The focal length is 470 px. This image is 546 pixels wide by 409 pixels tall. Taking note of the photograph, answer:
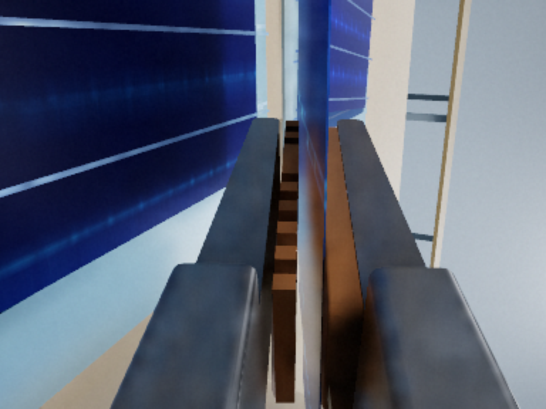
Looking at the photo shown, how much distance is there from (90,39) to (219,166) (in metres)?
0.081

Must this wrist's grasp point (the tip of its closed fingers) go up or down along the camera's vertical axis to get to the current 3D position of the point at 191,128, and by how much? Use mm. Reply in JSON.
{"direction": "up", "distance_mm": 22}

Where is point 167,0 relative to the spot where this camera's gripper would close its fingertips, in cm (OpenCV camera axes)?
(-4.0, -6.0, 7.9)

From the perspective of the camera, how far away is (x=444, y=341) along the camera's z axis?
0.029 meters

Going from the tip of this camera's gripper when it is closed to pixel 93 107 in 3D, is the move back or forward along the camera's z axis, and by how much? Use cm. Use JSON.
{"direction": "forward", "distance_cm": 5.6}

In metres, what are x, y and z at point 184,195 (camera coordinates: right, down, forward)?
(-0.033, -0.003, 0.177)

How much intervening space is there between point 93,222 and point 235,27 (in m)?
0.105

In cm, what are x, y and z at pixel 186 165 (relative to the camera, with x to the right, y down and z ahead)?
(-3.2, -1.4, 17.6)

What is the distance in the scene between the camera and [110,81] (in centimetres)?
13.5

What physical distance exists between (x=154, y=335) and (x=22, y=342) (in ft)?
0.414

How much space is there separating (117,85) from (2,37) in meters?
0.036

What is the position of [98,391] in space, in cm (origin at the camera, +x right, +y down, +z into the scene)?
(-6.2, 6.7, 17.2)

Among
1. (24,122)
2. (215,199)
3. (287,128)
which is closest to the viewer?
(287,128)

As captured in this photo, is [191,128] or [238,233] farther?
[191,128]

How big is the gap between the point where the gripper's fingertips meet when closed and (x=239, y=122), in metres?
0.140

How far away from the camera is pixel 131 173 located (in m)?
0.148

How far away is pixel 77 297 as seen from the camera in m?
0.153

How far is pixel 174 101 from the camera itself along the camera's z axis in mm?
164

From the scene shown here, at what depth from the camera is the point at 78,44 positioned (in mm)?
123

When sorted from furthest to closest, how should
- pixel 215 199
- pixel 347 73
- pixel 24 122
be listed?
pixel 347 73 > pixel 215 199 > pixel 24 122

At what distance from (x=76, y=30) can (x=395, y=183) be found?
0.754 meters

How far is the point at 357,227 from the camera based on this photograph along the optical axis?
0.048m

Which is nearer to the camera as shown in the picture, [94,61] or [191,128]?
[94,61]

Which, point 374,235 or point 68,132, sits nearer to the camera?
point 374,235

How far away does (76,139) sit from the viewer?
4.98 inches

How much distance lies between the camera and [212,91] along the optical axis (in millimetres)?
186

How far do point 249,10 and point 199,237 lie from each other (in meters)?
0.103
